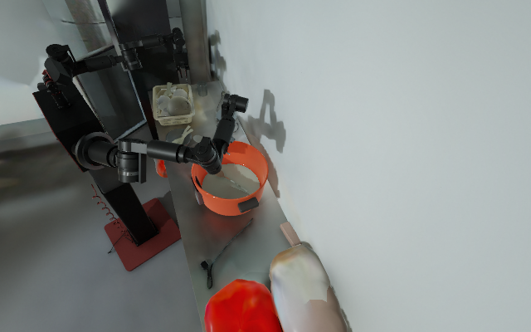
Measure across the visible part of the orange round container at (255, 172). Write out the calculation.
Real span ~ 43.9 cm
Edges: (196, 198), (267, 163)
Span in pixels = sqrt((267 - 196)**2 + (198 - 163)**2) = 79 px
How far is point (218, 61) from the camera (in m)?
2.195
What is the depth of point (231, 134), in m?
1.101
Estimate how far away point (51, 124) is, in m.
1.105
